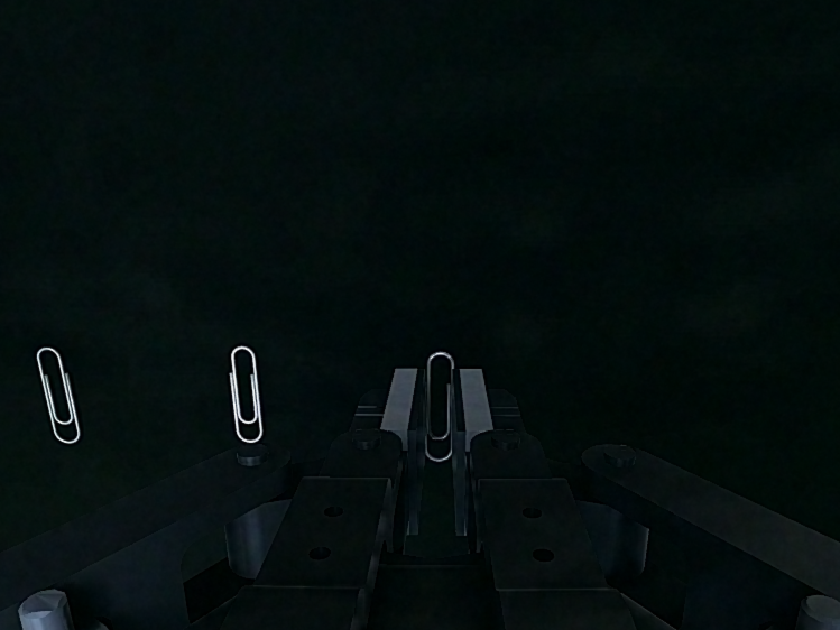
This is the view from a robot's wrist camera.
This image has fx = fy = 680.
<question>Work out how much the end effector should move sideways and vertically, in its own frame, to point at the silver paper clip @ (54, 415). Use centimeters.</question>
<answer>10.4 cm to the left; 1.1 cm down</answer>
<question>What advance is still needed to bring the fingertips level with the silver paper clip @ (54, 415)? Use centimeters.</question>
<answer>2.6 cm</answer>
